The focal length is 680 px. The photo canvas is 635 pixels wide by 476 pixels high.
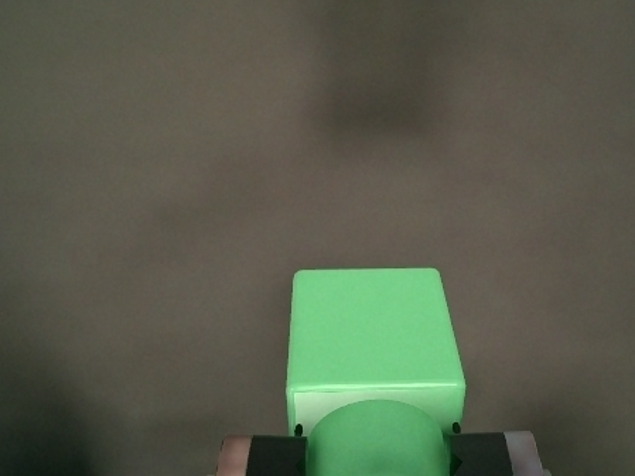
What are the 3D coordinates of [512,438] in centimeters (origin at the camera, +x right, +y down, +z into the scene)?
(3.3, 3.4, 11.4)

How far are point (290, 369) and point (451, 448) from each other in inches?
1.22

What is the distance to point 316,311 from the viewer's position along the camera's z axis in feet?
0.438

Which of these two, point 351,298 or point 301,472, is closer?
point 301,472

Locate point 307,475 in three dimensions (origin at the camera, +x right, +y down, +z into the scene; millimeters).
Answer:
(-2, 41, 117)

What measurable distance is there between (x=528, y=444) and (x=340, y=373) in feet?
0.112

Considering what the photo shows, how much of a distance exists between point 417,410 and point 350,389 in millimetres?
13

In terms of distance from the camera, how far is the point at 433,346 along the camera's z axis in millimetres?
124

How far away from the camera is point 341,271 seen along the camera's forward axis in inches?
5.67

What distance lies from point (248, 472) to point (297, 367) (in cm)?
1.9

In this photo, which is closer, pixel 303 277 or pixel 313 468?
pixel 313 468

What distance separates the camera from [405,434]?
0.113 metres

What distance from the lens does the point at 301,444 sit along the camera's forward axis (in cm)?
11.6

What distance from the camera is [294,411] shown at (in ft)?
0.394

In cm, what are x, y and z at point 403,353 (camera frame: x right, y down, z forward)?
(1.6, 2.1, 12.3)

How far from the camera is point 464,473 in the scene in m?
0.109

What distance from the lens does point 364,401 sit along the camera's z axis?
118mm

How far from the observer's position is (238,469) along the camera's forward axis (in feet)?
0.367

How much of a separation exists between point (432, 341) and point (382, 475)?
2.9cm
